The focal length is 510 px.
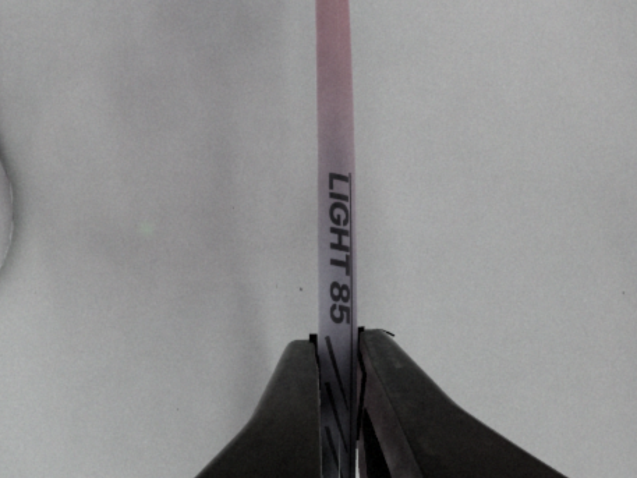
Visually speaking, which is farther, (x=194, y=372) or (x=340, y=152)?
(x=194, y=372)

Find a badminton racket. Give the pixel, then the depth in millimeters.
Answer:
(331, 7), 89 millimeters

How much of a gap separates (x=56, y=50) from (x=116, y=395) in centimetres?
12.5

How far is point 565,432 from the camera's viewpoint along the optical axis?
6.58 inches

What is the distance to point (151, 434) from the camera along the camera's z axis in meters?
0.16

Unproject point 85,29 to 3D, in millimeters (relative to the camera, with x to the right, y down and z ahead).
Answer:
(-86, -75, 162)

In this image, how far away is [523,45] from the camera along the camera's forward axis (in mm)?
174

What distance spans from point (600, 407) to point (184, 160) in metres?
0.18

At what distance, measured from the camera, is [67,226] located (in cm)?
15.9

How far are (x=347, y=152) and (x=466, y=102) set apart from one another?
0.10 m

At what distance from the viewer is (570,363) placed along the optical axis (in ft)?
0.55

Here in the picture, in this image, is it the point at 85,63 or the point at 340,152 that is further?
the point at 85,63

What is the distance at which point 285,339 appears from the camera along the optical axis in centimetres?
16.2

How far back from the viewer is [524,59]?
0.17 m

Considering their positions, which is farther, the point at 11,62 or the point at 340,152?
the point at 11,62

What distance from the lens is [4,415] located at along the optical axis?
0.15m

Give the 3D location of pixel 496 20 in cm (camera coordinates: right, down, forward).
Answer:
(6.9, -8.2, 17.3)

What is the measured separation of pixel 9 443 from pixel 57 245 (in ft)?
0.26
